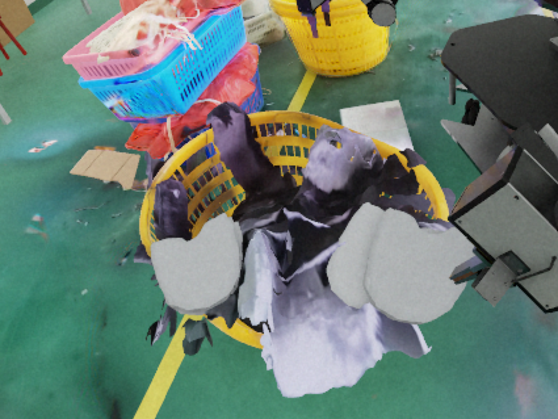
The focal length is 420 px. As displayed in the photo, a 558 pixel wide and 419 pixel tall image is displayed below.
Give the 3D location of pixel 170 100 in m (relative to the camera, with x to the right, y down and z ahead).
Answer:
(-0.285, -0.284, 1.035)

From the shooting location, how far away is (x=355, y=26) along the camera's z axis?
51.72 inches

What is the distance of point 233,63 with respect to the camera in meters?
1.21

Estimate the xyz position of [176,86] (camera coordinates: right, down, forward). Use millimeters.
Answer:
(-266, -320, 1025)

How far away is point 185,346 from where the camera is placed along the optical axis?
24.54 inches

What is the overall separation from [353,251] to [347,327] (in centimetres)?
11.5

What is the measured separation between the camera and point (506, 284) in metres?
0.32

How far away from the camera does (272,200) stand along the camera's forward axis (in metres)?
0.96

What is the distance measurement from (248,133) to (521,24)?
2.732ft

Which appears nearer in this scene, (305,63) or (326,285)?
(326,285)

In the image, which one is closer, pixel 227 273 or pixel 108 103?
pixel 227 273

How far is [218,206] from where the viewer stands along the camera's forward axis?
41.00 inches

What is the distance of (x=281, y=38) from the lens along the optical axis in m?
1.83

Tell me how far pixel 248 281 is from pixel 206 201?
1.678 ft

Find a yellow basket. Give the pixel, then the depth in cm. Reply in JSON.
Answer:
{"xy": [201, 221], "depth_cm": 100.4}

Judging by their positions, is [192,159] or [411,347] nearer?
[411,347]

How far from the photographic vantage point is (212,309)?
59.1cm

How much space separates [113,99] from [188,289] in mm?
735
